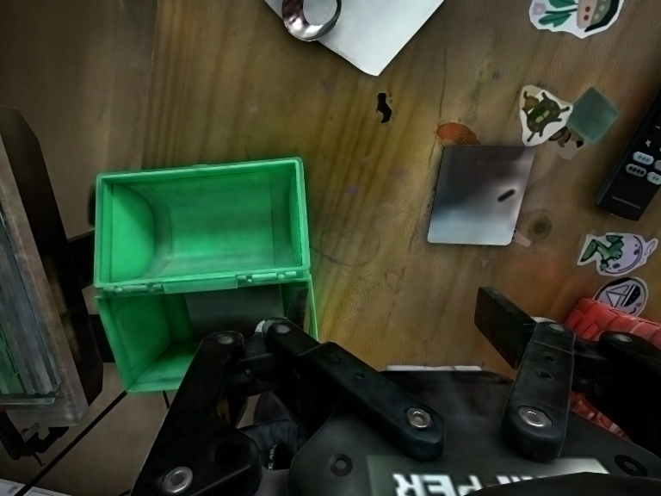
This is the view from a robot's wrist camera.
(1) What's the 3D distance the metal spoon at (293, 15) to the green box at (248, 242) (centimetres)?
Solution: They're about 15.6 centimetres apart.
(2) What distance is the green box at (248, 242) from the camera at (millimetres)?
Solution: The green box at (248, 242) sits about 238 millimetres away.
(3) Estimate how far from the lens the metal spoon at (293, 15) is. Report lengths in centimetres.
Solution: Its depth is about 19.9 centimetres.
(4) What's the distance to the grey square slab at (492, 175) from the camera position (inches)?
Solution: It's roughly 9.2 inches from the lens.
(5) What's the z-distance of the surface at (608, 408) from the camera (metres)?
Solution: 0.105 metres, roughly.
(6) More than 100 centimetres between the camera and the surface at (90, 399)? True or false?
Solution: False.
